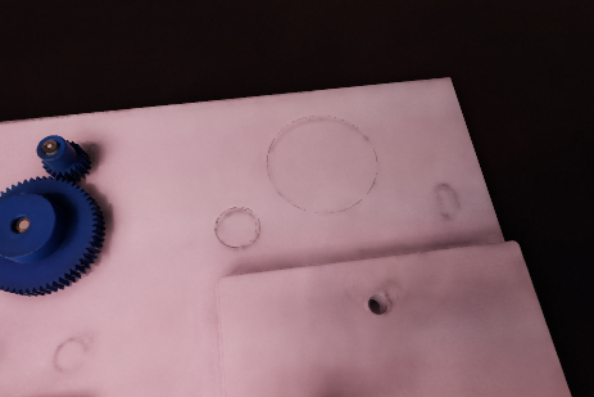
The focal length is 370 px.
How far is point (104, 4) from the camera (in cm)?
26.0
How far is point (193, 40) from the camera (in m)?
0.250
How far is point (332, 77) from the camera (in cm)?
24.1
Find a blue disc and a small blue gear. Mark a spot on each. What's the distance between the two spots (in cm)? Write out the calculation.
Blue disc: at (48, 202), depth ≈ 18.2 cm
Small blue gear: at (69, 159), depth ≈ 19.7 cm
Offset across the image ≈ 2.4 cm
Depth offset = 19.7 − 18.2 = 1.5 cm
Total distance = √(offset across the image² + depth offset²) = √(2.4² + 1.5²) = 2.8 cm
